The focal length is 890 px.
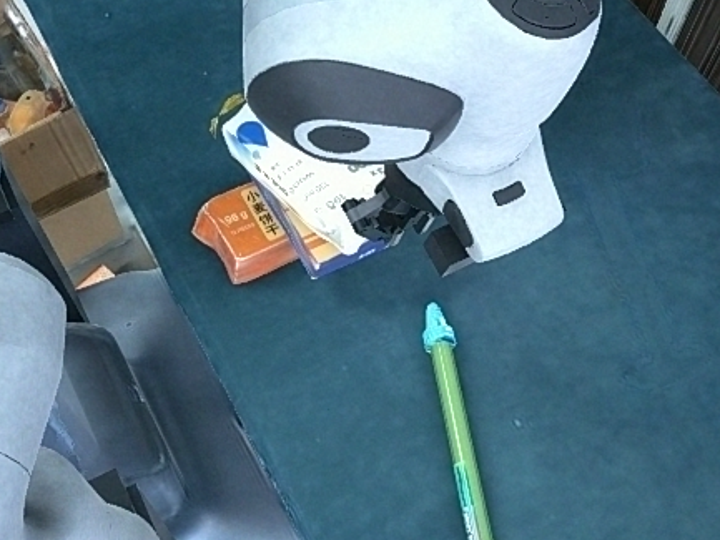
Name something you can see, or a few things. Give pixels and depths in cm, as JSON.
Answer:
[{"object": "cracker box", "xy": [245, 250], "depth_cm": 92.7}]

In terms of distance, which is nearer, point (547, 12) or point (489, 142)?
point (547, 12)

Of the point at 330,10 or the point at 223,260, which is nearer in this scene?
the point at 330,10

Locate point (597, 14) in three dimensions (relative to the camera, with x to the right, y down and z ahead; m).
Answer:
(0.115, -0.124, 0.426)

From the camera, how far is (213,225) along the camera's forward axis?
950 mm

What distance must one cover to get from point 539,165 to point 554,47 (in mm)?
140

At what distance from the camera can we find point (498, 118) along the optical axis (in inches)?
18.24

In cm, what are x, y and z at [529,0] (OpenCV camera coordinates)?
(7.8, -12.3, 40.5)

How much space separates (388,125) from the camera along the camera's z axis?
43.8 cm

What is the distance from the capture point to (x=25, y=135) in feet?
4.951

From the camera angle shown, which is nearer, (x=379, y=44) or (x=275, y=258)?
(x=379, y=44)

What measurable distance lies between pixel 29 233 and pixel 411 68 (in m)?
0.751

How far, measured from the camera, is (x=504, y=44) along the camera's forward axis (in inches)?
16.13

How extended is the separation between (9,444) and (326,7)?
28.7 cm

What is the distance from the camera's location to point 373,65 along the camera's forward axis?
1.396 ft

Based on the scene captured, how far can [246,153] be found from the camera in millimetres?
895

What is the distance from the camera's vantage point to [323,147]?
468mm

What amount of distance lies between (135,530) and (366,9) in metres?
0.524
